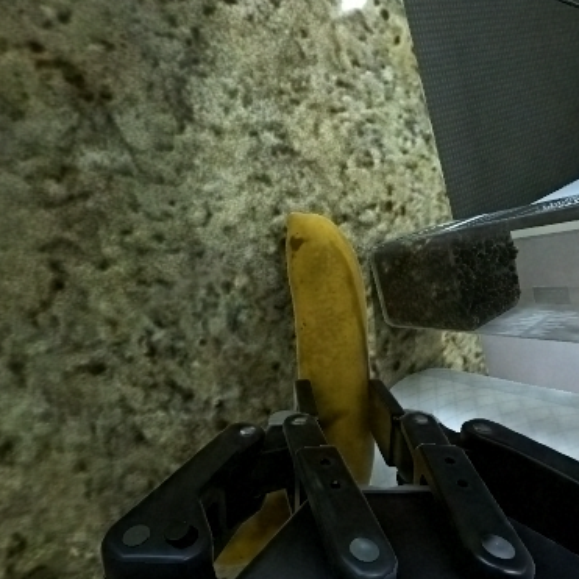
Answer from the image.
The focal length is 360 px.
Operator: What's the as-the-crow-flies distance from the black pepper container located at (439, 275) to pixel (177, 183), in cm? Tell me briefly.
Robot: The 3D distance between the black pepper container located at (439, 275) and pixel (177, 183) comes to 14.0 centimeters.
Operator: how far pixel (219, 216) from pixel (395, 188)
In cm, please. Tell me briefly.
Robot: The straight-line distance between pixel (219, 216) and pixel (395, 188) is 12.6 centimeters.
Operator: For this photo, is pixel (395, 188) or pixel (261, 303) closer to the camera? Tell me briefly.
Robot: Measured from the camera, the closer of pixel (395, 188) and pixel (261, 303) is pixel (261, 303).
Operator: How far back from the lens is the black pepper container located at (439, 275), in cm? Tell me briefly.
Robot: The z-distance from the camera to the black pepper container located at (439, 275) is 19.4 centimeters.
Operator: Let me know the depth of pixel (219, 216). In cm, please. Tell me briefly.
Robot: Looking through the camera, pixel (219, 216) is about 18.6 centimeters away.
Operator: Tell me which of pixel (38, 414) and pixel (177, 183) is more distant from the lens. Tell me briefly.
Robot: Given pixel (38, 414) and pixel (177, 183), the farther one from the lens is pixel (177, 183).
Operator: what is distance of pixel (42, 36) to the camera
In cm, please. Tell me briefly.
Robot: Pixel (42, 36) has a depth from the camera of 15.0 centimeters.
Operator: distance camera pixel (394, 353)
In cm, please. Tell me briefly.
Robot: Pixel (394, 353) is at a depth of 24.5 centimeters.
